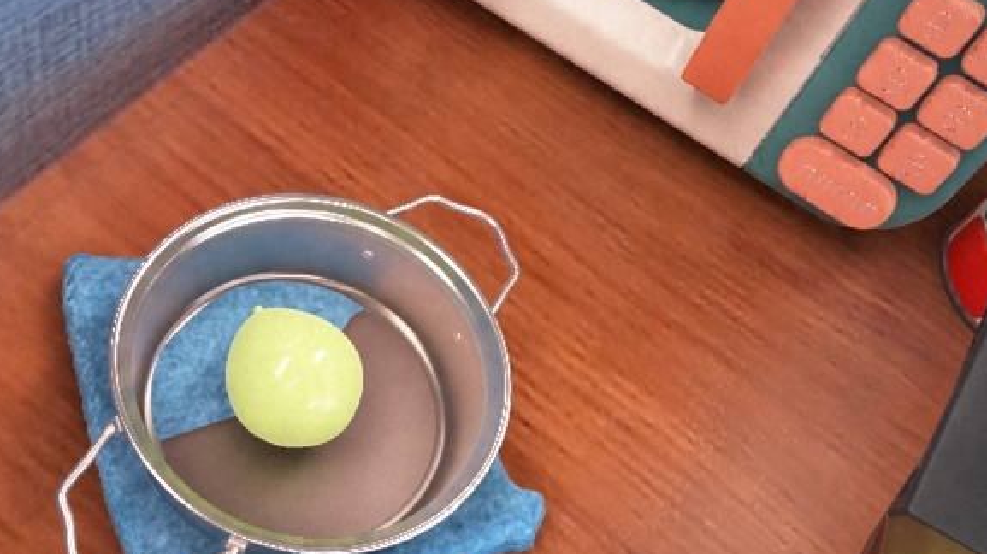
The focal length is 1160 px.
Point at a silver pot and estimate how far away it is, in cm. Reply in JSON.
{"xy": [449, 431], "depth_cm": 32.3}
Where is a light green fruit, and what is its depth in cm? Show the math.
Position in the image: (313, 385)
Opposite edges: (226, 362), (360, 396)
Size in the image = √((360 - 226)² + (396 - 362)²) = 138 px
Real size ≈ 3.5 cm
Depth = focal length · real size / size in the image = 1160 · 3.5 / 138 = 29.4 cm
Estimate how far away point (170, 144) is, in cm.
36.3
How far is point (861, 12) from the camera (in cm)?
34.7
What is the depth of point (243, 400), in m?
0.285
